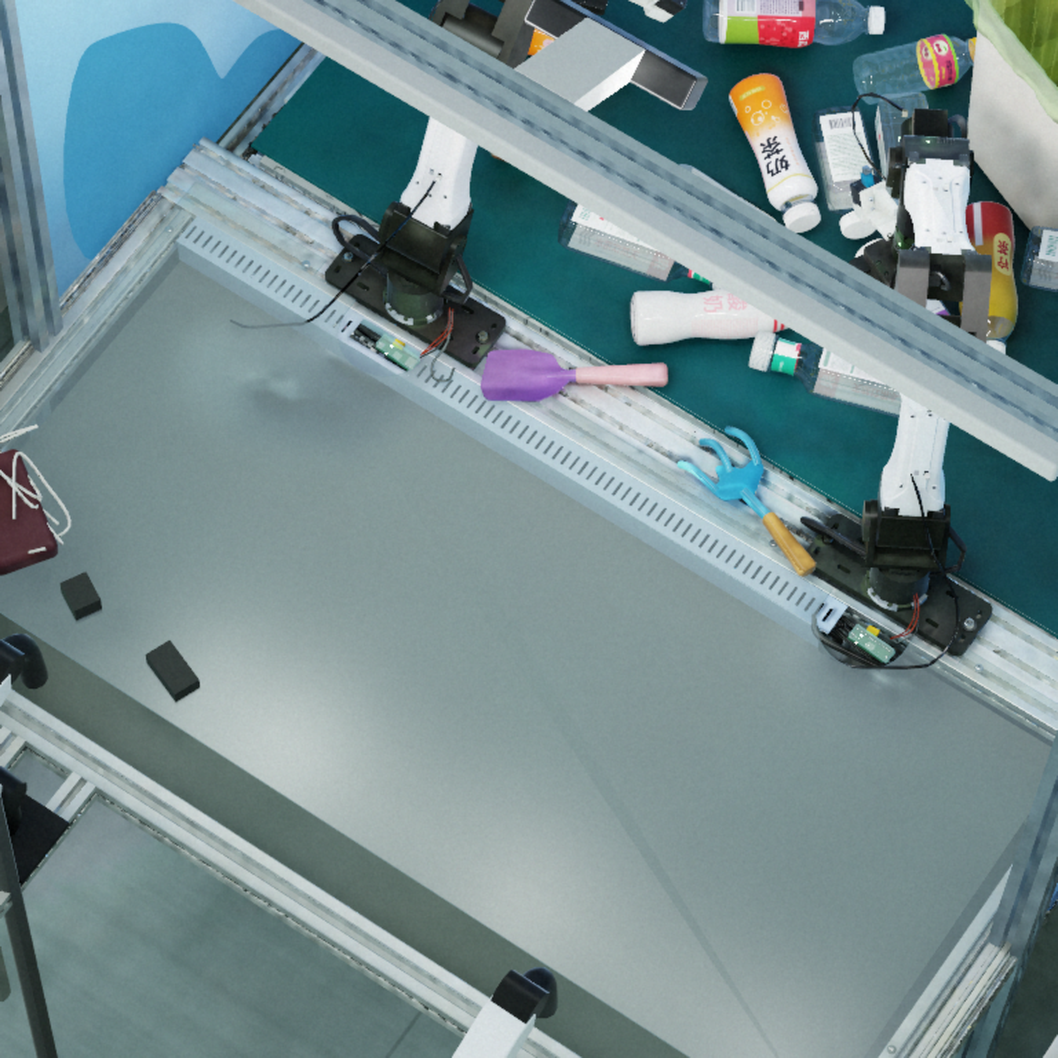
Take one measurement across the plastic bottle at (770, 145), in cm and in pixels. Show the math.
Physical size ≈ 5.0 cm
Edge pixels: (753, 152), (796, 136)
Size in pixels = √((796 − 753)² + (152 − 136)²) = 46 px
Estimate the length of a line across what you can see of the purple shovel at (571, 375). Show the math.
Physical size ≈ 20.0 cm
Edge pixels: (482, 375), (668, 375)
Size in pixels = 668 − 482 = 186 px
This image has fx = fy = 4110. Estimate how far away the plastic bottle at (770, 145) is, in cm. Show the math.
Depth = focal length × physical size / size in pixels = 4110 × 5.0 / 46 = 446.7 cm
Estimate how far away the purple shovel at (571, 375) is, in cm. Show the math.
Depth = focal length × physical size / size in pixels = 4110 × 20.0 / 186 = 441.9 cm
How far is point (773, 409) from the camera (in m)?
4.433
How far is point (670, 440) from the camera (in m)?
4.414
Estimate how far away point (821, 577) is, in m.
4.352
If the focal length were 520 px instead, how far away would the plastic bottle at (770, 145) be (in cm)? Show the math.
Depth = focal length × physical size / size in pixels = 520 × 5.0 / 46 = 56.5 cm
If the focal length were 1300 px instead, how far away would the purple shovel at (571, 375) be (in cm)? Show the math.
Depth = focal length × physical size / size in pixels = 1300 × 20.0 / 186 = 139.8 cm
